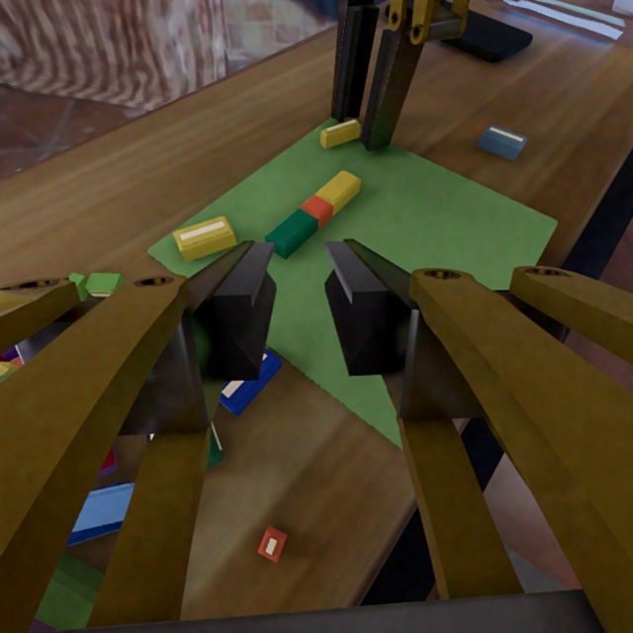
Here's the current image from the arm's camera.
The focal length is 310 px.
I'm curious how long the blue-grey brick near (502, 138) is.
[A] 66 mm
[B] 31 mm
B
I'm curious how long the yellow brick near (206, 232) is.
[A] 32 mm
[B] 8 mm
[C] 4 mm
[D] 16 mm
A
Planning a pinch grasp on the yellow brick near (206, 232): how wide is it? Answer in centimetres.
1.8 cm
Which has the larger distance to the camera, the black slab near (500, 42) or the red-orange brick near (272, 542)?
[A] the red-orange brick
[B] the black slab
B
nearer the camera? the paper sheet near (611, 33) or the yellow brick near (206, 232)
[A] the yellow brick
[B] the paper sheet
A
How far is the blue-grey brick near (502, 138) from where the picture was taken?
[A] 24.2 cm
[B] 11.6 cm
A
